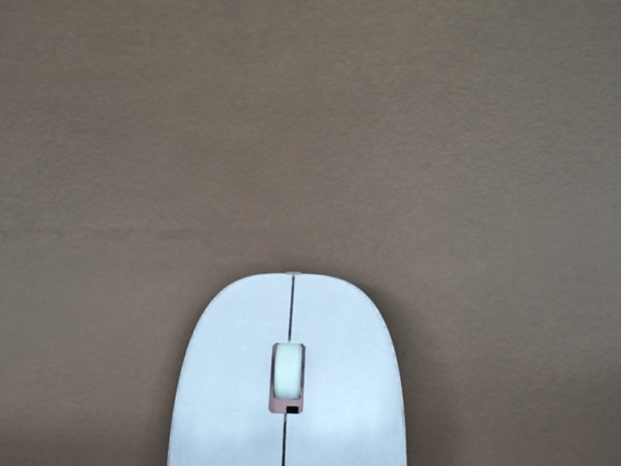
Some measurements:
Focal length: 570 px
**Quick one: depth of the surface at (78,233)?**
In this image, the depth of the surface at (78,233) is roughly 0.179 metres.

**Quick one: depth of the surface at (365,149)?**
In this image, the depth of the surface at (365,149) is roughly 0.181 metres.

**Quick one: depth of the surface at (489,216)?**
In this image, the depth of the surface at (489,216) is roughly 0.176 metres.

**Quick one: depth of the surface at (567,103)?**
In this image, the depth of the surface at (567,103) is roughly 0.182 metres.

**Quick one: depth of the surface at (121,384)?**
In this image, the depth of the surface at (121,384) is roughly 0.169 metres.

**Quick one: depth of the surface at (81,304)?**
In this image, the depth of the surface at (81,304) is roughly 0.174 metres.

